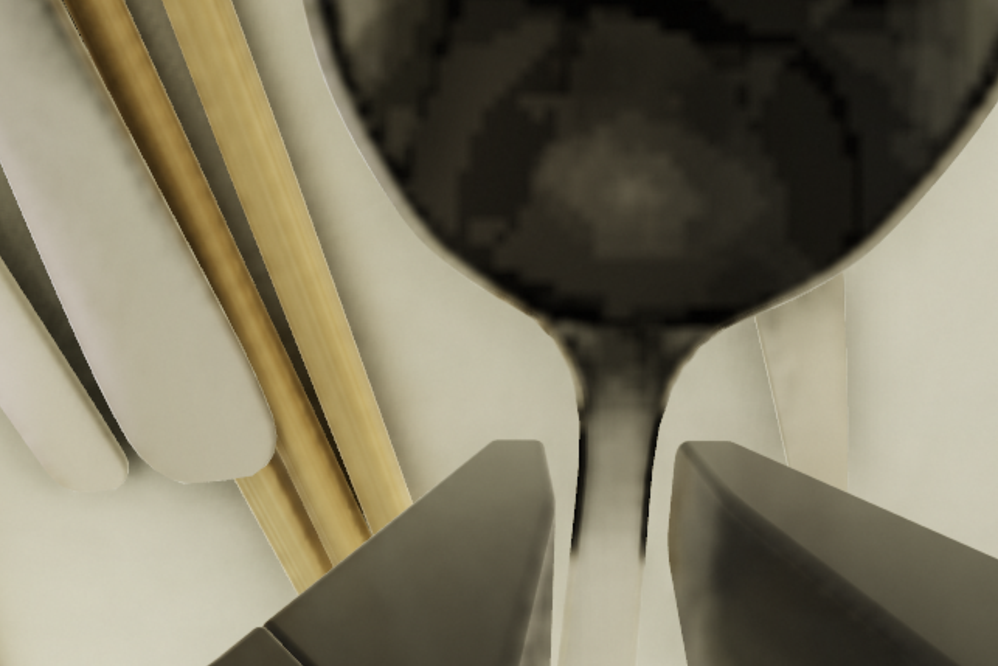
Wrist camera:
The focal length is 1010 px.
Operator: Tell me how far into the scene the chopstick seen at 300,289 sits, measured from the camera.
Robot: 11.6 centimeters
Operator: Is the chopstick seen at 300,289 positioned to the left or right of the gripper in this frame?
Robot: Left
